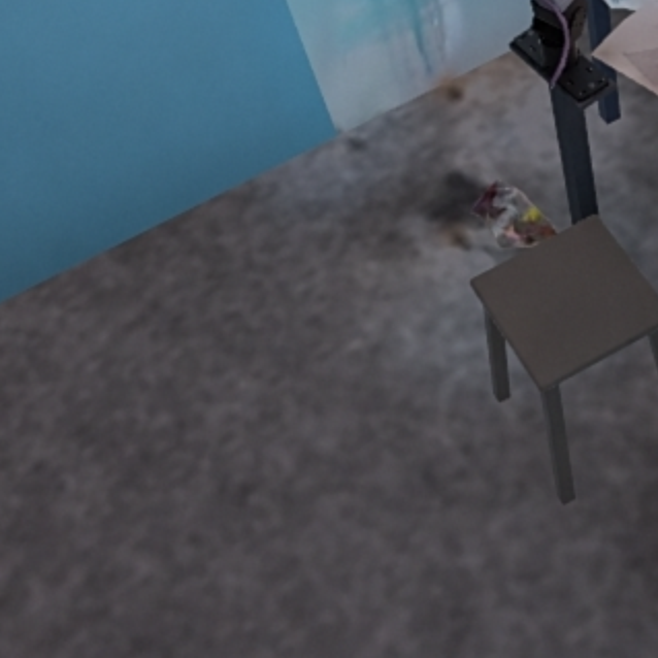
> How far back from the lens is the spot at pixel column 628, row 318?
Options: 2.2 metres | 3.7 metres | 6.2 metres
2.2 metres
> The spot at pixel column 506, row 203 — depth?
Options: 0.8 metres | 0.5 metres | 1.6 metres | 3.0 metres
3.0 metres
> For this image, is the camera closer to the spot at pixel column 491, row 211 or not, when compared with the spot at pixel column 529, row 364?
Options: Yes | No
No
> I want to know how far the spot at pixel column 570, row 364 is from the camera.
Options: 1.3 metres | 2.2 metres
2.2 metres
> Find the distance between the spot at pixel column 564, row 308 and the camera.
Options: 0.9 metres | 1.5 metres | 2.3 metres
2.3 metres
